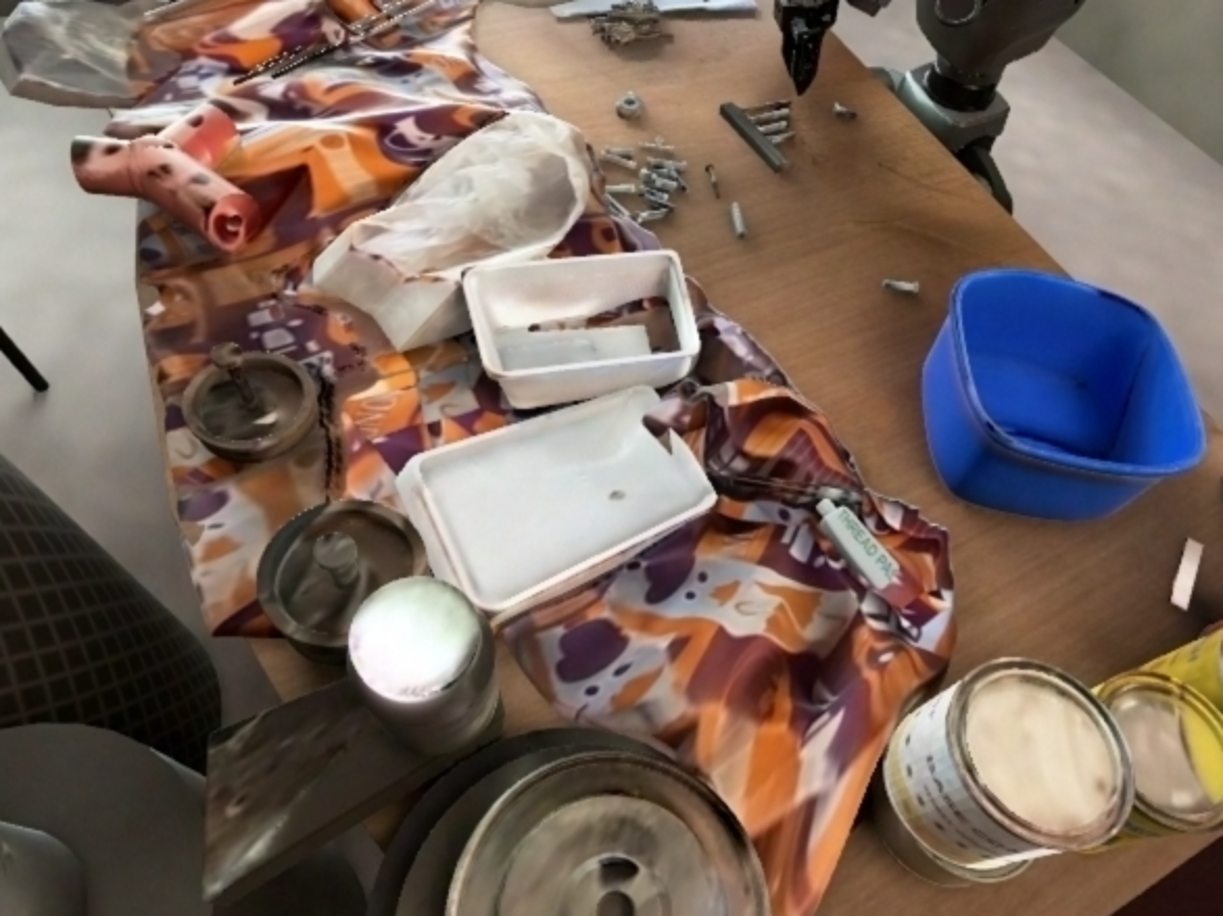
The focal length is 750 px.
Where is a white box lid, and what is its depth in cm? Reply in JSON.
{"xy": [485, 499], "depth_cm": 58.9}
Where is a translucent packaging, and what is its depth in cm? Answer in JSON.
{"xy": [69, 40], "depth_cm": 79.8}
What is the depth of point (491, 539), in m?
0.574
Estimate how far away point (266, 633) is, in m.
0.529
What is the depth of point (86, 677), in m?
0.834
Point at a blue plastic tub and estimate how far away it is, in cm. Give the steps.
Location: (1000, 412)
Edge pixels: (1064, 277), (1064, 521)
Span in the image = 521 − 277 = 244 px
Physical span ≈ 22.0 cm
Depth = focal length × physical span ÷ span in the image = 750 × 22.0 ÷ 244 = 67.6 cm
